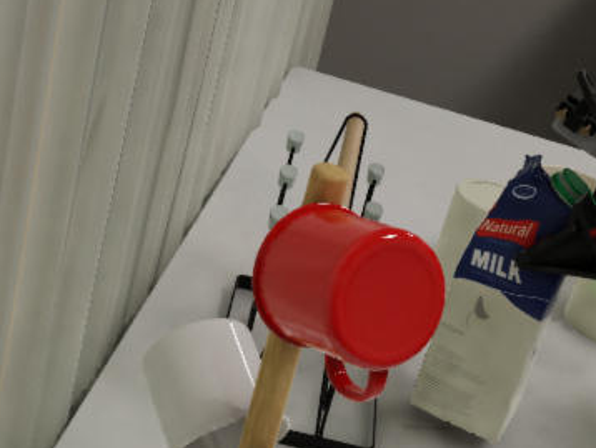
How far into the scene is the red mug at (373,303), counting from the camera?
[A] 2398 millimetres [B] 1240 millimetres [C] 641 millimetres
C
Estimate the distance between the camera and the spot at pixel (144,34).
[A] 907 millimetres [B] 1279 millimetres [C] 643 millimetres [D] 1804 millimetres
A
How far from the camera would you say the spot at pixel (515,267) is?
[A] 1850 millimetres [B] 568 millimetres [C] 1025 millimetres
C
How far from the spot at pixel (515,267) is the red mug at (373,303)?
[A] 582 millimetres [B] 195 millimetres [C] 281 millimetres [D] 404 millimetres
D
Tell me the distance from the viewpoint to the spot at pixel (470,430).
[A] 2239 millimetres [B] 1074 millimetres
B
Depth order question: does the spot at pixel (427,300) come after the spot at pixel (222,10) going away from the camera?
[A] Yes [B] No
B
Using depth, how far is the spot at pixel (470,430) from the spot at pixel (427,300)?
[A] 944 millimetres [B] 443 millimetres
B
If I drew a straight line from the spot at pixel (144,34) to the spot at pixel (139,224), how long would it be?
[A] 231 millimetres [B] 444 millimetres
A
